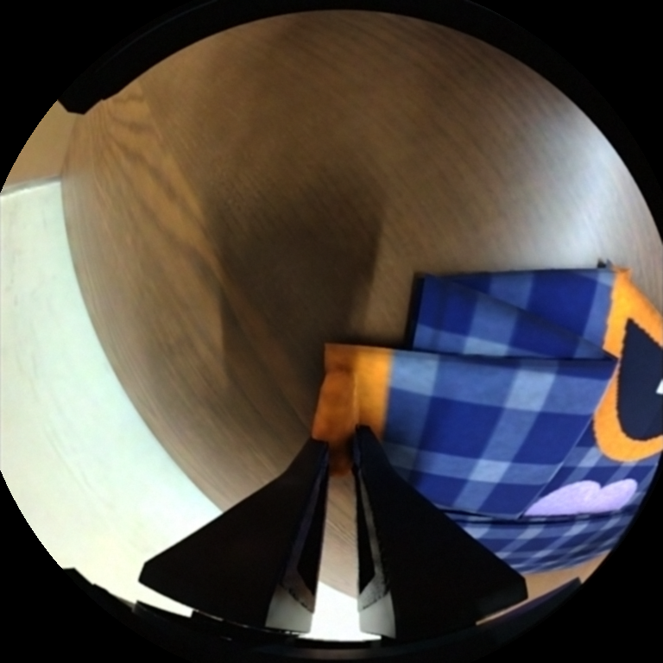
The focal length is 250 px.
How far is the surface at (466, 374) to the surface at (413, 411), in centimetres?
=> 2.3 centimetres.
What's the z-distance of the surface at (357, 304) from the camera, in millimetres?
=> 86 millimetres.
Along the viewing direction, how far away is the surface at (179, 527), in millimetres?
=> 245 millimetres.
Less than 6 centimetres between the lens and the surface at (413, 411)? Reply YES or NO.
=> NO.
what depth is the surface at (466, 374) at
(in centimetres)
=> 6.5 centimetres.
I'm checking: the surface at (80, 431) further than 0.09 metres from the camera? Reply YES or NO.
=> YES.
